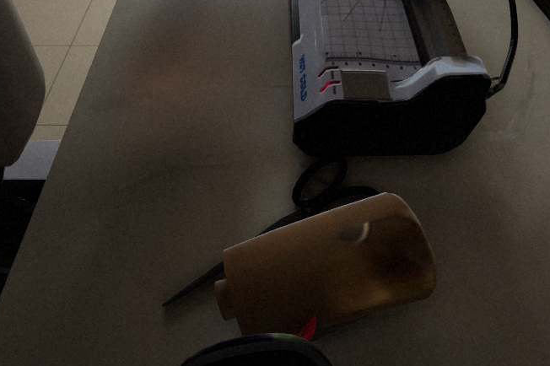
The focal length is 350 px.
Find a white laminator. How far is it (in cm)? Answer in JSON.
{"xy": [390, 81], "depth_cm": 25.1}
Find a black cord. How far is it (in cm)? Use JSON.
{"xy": [514, 13], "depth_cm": 31.0}
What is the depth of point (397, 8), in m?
0.29
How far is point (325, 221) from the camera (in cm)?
20.3
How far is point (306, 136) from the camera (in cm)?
27.2
